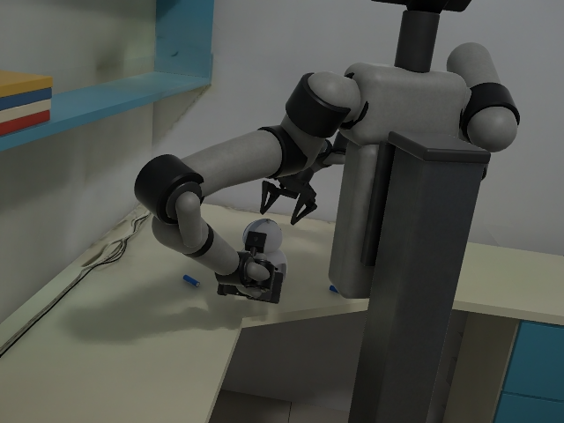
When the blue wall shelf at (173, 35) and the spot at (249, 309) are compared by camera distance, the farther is the blue wall shelf at (173, 35).
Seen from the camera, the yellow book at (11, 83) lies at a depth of 0.8 m.
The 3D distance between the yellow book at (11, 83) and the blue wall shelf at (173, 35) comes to 1.0 m.
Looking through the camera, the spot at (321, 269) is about 1.6 m away.
